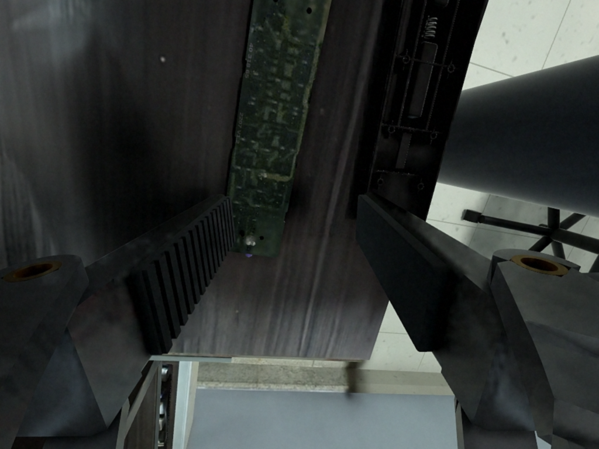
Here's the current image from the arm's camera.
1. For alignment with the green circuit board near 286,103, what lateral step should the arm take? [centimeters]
0.5 centimetres left, more or less.
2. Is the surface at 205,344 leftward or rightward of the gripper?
For the surface at 205,344, it's left.
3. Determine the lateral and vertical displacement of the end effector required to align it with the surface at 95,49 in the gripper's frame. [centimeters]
Jog 9.8 centimetres left and 7.4 centimetres up.
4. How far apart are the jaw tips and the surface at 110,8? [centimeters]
That's about 13.3 centimetres.
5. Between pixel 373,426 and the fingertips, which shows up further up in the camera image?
In the camera image, the fingertips appear further up.
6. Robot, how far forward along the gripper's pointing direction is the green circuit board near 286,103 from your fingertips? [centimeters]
Roughly 4.4 centimetres.
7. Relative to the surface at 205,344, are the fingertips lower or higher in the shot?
In the shot, the fingertips appear higher than the surface at 205,344.
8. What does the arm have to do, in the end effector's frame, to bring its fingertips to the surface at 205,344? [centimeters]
Move 6.7 centimetres left, 11.0 centimetres down and 3.8 centimetres forward.
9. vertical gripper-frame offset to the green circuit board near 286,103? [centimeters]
You need 5.0 centimetres up.
